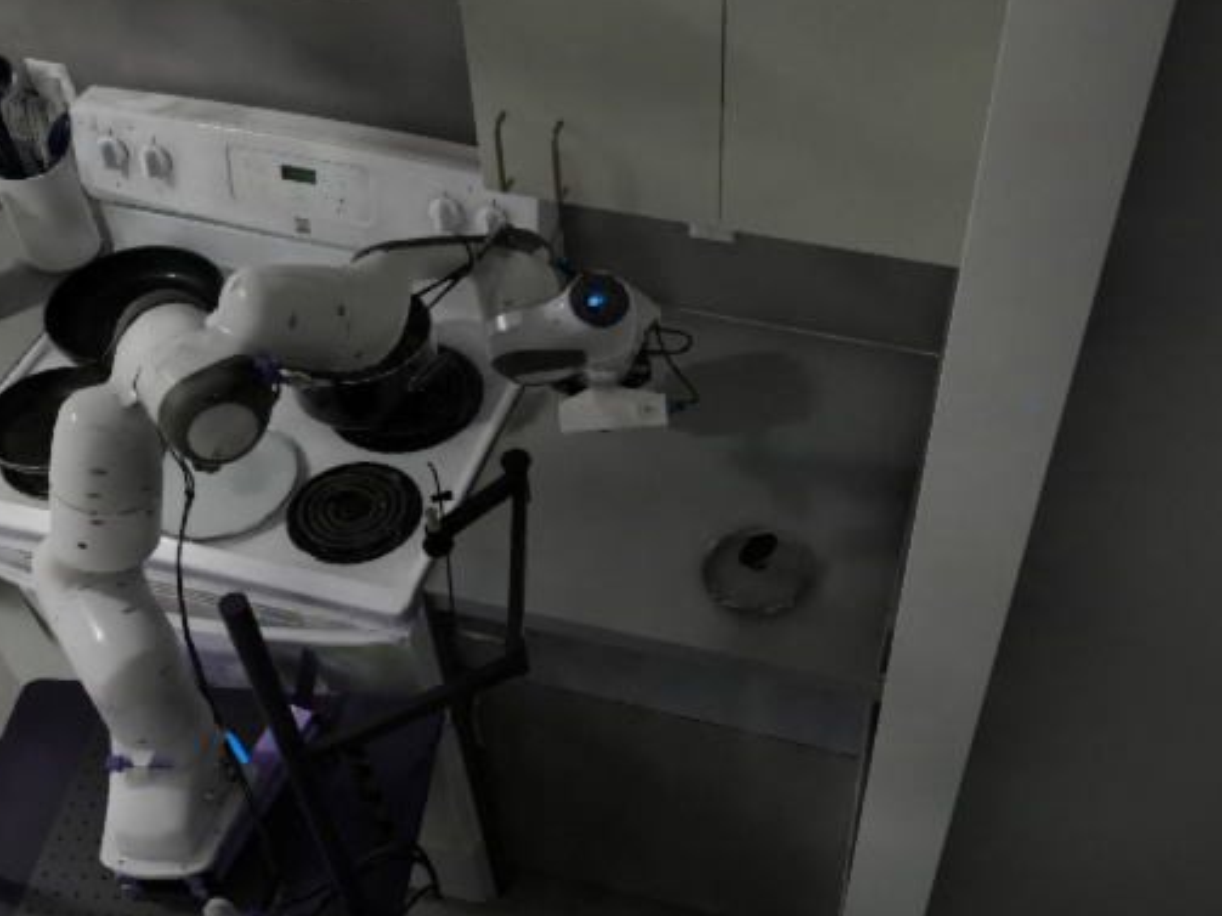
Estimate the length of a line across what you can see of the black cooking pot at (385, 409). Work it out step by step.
True size ≈ 20.0 cm
Edges: (315, 420), (436, 354)
Apparent size = √((436 − 315)² + (420 − 354)²) = 138 px
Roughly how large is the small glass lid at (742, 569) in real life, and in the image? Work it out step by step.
True size ≈ 15.1 cm
Edges: (699, 569), (810, 569)
Apparent size = 810 − 699 = 111 px
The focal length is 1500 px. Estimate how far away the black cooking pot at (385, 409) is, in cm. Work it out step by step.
Distance = focal length × true size ÷ apparent size = 1500 × 20.0 ÷ 138 = 217.4 cm
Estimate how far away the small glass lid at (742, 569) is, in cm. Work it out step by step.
Distance = focal length × true size ÷ apparent size = 1500 × 15.1 ÷ 111 = 204.1 cm
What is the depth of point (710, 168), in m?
1.760
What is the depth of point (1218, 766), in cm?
202.6
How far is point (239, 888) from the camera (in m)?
1.896
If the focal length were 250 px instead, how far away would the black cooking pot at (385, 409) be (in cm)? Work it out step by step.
Distance = focal length × true size ÷ apparent size = 250 × 20.0 ÷ 138 = 36.2 cm
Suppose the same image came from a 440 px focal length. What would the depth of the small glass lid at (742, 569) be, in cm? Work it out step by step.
Distance = focal length × true size ÷ apparent size = 440 × 15.1 ÷ 111 = 59.9 cm
